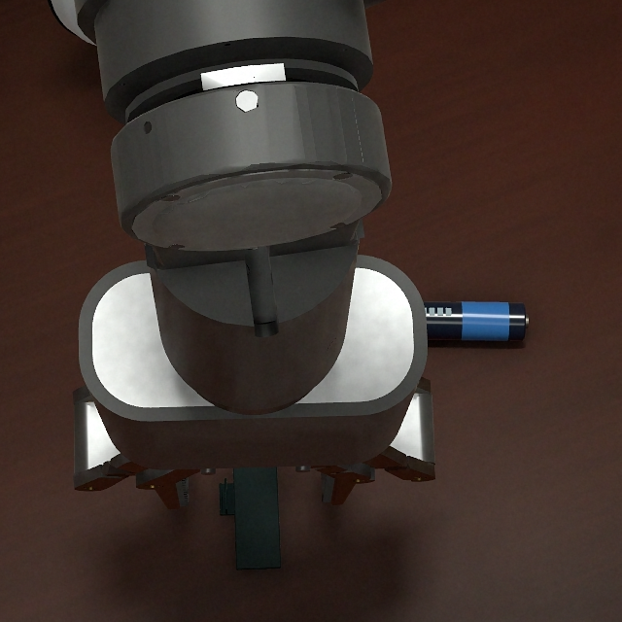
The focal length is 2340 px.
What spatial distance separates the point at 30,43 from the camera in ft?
3.008

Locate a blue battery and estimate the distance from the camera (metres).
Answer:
(498, 323), 0.845 metres

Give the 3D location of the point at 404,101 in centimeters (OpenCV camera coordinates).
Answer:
(3.6, -8.1, 90.6)

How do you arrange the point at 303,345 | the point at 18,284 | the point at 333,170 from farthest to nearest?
the point at 18,284
the point at 303,345
the point at 333,170

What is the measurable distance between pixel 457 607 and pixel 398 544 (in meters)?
0.031

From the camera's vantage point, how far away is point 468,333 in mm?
846

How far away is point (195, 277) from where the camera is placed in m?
0.508

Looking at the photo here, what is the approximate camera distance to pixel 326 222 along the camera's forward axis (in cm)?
48.0

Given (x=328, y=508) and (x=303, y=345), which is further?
(x=328, y=508)

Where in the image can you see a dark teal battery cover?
(257, 501)

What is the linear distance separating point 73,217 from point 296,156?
1.436 feet

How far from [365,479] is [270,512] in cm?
9.1

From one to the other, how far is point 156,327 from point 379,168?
0.163 meters

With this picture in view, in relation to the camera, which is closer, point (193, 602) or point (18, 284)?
point (193, 602)

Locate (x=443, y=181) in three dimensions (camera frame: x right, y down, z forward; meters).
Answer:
(0.050, -0.049, 0.889)

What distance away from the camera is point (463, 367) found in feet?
2.791

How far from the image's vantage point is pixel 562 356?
33.60 inches

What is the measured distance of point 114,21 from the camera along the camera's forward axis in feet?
1.539

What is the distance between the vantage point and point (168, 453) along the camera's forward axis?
2.158 ft
